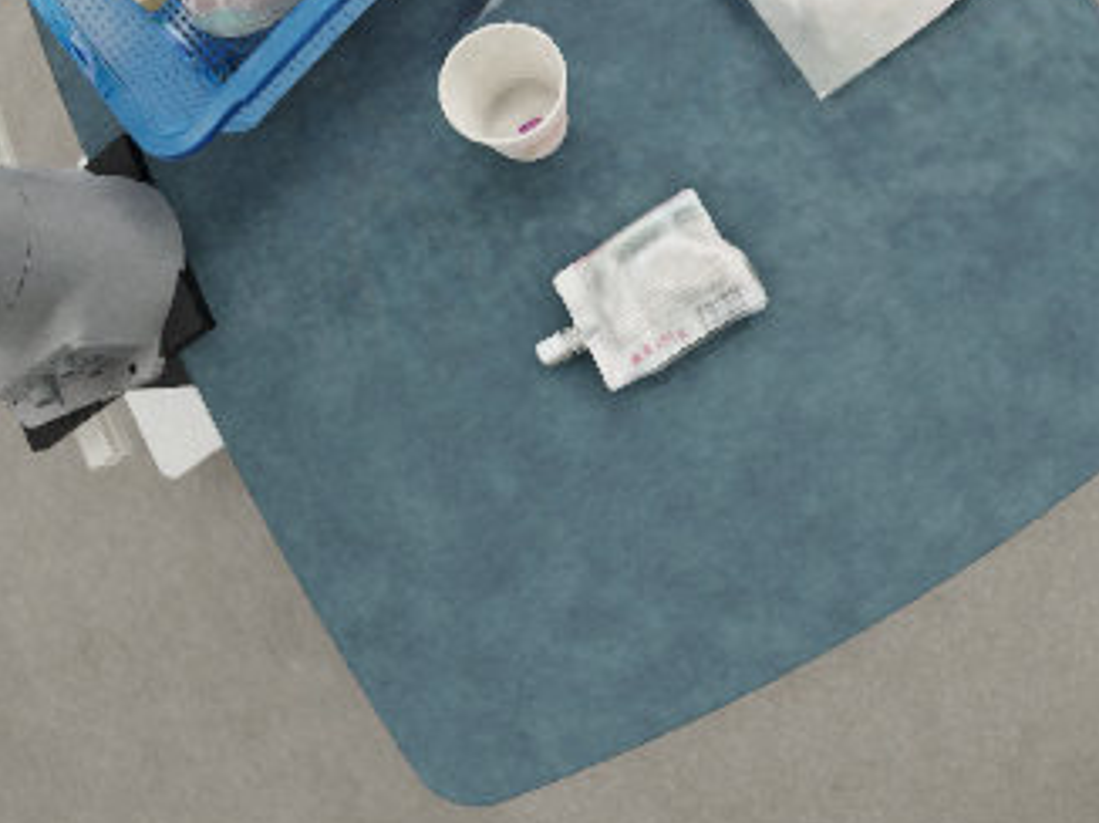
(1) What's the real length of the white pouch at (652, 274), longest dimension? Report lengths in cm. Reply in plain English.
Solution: close to 11.3cm
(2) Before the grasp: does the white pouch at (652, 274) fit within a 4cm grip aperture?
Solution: no
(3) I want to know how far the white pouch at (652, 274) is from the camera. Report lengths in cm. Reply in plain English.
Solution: 44.6cm or so.
